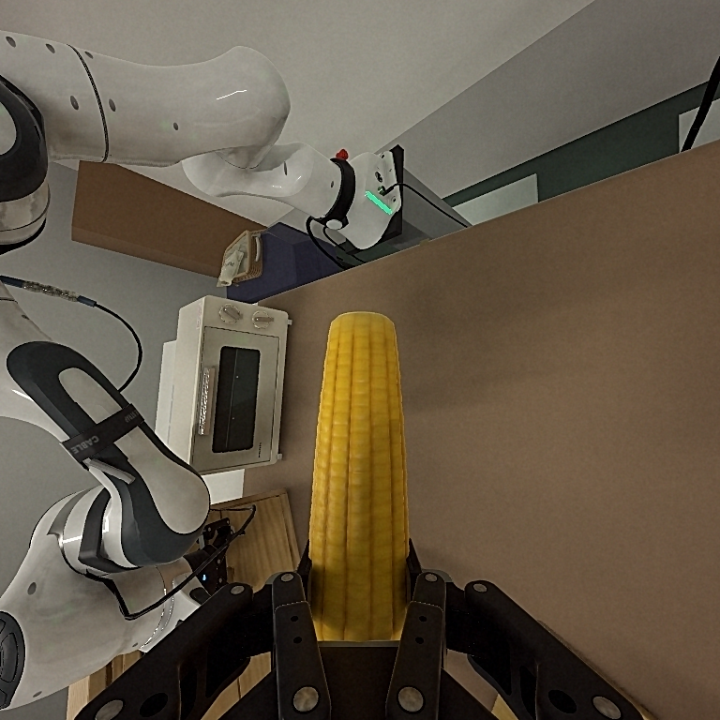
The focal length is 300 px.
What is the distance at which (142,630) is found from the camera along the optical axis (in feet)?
1.088

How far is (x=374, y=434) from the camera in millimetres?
142

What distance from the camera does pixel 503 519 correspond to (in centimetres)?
35.5

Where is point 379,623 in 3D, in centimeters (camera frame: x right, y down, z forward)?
(0.8, 11.3, 12.9)

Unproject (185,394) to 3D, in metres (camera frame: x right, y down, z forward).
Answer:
(-0.372, 0.073, 0.644)

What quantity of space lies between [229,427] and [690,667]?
0.679 metres

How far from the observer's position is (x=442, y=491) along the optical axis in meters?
0.415

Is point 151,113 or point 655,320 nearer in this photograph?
point 655,320

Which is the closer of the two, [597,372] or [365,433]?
[365,433]

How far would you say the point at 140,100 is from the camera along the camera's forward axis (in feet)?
1.189

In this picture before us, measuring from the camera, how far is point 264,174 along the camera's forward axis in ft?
1.802

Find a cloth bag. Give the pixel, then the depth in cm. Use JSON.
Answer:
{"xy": [227, 271], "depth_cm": 138.5}

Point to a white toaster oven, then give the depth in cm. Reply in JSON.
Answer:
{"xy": [242, 352], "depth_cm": 65.9}

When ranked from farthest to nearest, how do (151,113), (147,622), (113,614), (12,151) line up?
(151,113)
(147,622)
(113,614)
(12,151)

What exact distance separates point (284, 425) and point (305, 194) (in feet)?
1.637

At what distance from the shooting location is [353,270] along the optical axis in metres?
0.591

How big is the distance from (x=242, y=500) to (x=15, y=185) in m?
0.571

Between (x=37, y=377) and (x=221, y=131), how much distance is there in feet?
1.250

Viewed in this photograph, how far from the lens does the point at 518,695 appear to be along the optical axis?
9.6 cm
